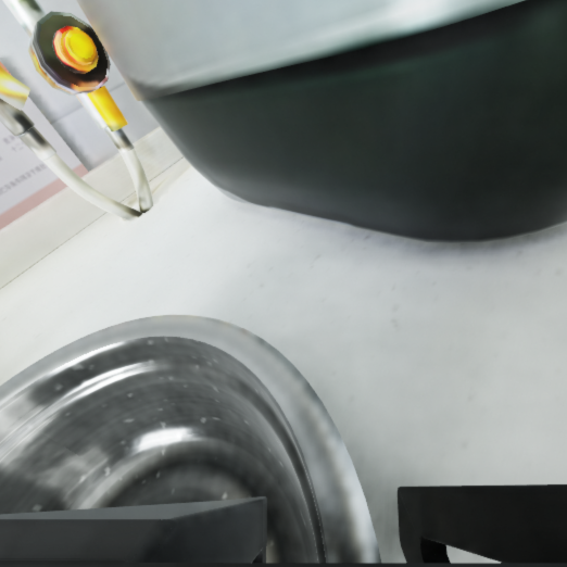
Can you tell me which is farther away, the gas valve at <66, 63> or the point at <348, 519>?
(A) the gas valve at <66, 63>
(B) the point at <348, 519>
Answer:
(A)
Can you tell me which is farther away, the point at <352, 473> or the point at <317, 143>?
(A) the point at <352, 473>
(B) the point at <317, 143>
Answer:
(B)
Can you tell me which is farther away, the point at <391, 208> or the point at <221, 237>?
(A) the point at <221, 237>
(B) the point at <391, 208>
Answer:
(A)
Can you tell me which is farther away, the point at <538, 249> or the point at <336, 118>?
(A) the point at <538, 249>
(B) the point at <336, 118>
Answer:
(A)
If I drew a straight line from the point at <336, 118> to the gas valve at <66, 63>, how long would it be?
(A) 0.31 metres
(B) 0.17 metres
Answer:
(A)
